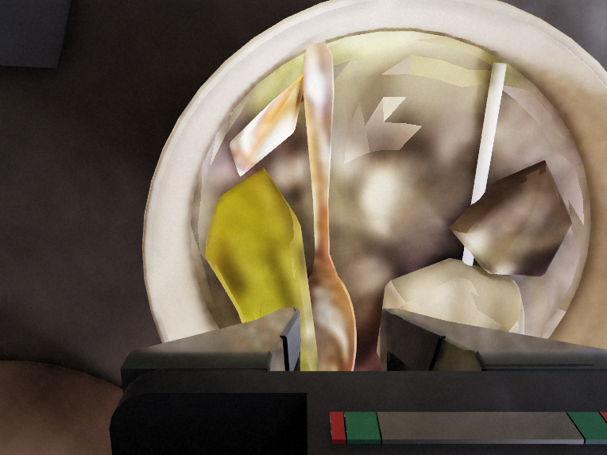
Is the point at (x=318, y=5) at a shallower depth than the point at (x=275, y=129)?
Yes.
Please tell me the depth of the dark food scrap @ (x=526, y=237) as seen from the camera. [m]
0.263
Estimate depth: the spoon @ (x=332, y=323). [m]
0.280
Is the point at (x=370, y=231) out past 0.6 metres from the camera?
No.
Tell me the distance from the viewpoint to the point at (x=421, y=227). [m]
0.272
